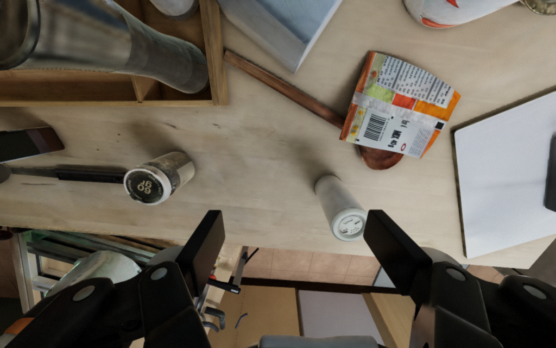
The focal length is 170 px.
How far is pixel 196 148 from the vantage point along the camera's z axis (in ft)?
0.950

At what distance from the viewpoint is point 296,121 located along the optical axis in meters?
0.274

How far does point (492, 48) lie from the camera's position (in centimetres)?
23.8

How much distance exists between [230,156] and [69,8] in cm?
22.0

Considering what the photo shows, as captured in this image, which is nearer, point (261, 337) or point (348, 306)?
point (261, 337)

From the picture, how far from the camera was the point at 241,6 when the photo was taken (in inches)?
5.84

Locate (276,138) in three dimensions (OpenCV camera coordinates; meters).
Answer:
(-0.002, -0.057, 0.284)

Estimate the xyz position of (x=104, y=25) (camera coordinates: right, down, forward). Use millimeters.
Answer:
(-99, -85, 99)

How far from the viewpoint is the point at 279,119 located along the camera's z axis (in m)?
0.273

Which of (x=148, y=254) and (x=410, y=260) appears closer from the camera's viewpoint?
(x=410, y=260)

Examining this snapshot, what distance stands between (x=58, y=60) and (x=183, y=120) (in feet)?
0.629

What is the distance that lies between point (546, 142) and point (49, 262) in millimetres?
1174

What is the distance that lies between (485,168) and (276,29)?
40.0cm

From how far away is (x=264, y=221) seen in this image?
0.344 meters

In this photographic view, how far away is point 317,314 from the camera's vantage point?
1411 mm

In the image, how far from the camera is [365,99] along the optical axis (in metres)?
0.236

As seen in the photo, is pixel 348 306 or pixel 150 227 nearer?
pixel 150 227

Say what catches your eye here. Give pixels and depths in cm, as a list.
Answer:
- white shaker can [332,190]: 25.5 cm
- brown bottle [10,150]: 22.9 cm
- black handled spoon [99,173]: 29.2 cm
- white rectangular board [512,165]: 29.2 cm
- wooden spoon [255,70]: 23.7 cm
